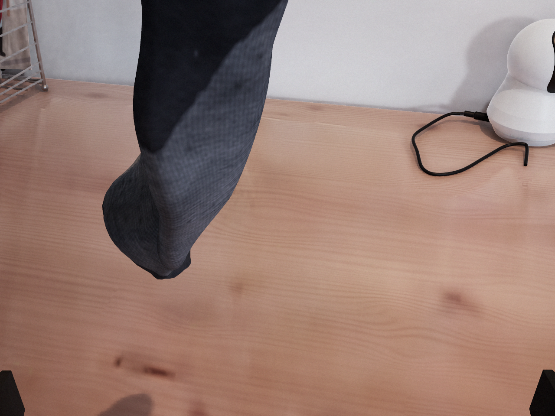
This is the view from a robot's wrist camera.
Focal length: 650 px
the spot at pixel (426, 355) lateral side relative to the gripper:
Right.
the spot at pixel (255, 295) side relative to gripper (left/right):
Left.
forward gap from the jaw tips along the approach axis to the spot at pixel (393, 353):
7.8 in.
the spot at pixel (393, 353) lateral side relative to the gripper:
Right.
